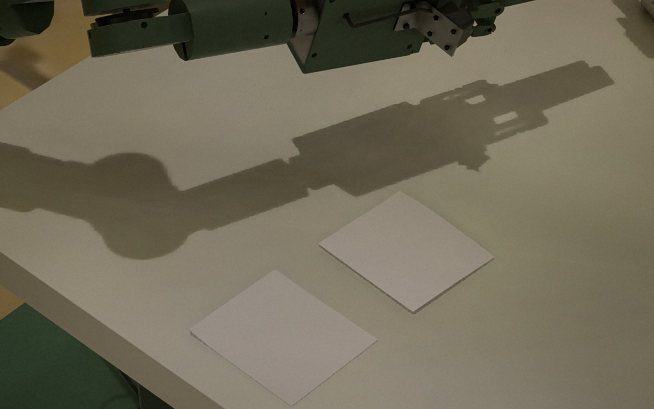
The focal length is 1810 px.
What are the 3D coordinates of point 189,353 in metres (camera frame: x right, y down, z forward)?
(-0.088, 0.096, 1.164)

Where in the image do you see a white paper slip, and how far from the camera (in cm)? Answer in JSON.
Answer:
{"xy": [265, 337], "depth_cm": 117.3}

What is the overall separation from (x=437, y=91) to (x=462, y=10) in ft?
0.42

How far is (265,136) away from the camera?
1.33m

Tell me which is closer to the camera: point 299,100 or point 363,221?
point 363,221

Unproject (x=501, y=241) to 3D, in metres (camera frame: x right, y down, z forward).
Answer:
(0.120, 0.025, 1.243)

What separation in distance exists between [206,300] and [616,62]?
400 millimetres

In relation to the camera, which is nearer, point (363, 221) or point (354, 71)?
point (363, 221)

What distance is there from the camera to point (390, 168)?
1.30 meters

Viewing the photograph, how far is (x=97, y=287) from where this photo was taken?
1210 mm

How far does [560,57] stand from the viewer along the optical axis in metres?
1.40

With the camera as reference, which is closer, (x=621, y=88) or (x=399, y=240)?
(x=399, y=240)

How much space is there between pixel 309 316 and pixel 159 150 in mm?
204

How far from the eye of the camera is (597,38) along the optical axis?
1418mm

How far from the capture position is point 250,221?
4.129 feet

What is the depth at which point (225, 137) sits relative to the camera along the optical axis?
132.8cm

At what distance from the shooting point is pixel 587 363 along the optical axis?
1.16 m

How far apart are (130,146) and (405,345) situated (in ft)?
0.92
